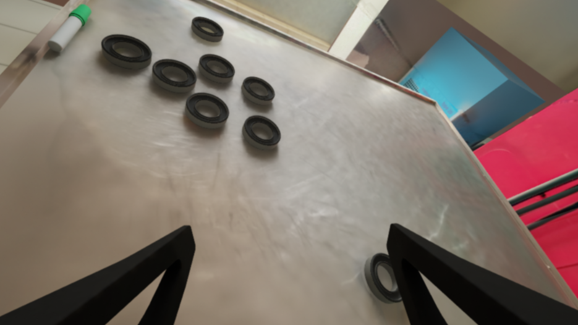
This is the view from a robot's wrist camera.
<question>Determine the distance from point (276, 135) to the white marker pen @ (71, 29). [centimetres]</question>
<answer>37.3 centimeters</answer>
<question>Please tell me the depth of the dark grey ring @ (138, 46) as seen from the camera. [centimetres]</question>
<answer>43.4 centimeters</answer>
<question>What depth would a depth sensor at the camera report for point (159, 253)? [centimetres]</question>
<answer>8.5 centimeters</answer>
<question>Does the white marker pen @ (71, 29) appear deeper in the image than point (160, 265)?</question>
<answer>Yes</answer>
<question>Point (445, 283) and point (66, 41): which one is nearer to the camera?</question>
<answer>Point (445, 283)</answer>
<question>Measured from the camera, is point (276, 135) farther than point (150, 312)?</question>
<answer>Yes</answer>
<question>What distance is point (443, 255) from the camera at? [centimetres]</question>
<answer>7.7 centimeters</answer>
